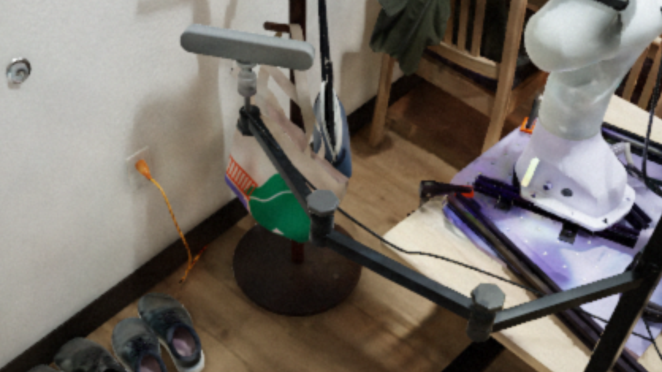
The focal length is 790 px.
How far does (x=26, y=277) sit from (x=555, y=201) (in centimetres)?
126.3

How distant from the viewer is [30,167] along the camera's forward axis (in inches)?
69.81

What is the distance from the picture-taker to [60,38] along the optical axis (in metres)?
1.67

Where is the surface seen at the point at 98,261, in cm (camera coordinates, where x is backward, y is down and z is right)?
(-211.9, 20.3, -61.8)

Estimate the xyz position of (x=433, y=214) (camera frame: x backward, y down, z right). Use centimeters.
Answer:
(-147.8, 5.4, 19.1)

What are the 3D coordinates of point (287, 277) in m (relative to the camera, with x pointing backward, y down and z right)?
(-2.374, 0.276, -0.130)

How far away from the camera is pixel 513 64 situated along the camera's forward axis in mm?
2210

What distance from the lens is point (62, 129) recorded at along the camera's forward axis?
179.1 cm

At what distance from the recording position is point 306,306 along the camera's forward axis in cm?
230.3

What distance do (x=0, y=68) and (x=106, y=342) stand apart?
3.013 feet

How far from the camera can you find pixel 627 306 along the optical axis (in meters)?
1.04

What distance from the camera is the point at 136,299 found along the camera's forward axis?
232.4 cm

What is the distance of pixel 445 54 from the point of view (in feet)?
7.68

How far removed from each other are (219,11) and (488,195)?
2.930 ft

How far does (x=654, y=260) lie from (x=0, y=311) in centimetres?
154.3

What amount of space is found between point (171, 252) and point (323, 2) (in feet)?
3.25

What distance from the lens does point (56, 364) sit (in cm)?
214.7
